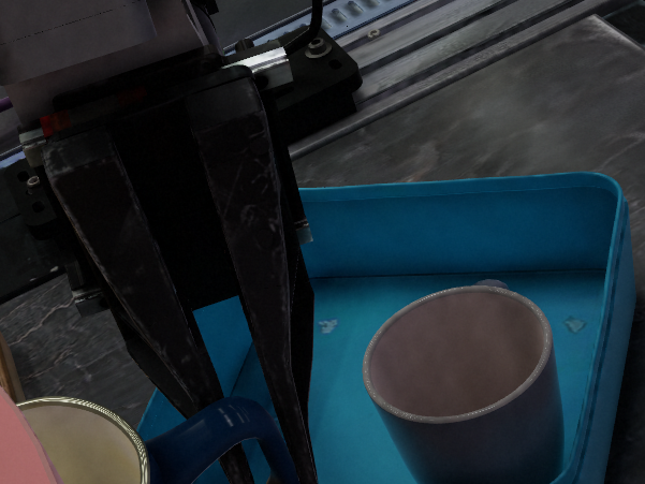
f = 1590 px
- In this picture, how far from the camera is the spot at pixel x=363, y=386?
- 705 millimetres.
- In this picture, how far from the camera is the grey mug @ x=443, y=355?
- 615 millimetres.
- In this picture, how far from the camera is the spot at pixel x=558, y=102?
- 833 millimetres.
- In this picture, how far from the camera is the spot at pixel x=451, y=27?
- 922 millimetres.
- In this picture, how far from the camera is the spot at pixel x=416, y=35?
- 921 millimetres.
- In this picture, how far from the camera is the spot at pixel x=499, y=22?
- 907 millimetres.
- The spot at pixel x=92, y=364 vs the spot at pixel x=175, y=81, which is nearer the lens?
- The spot at pixel x=175, y=81.
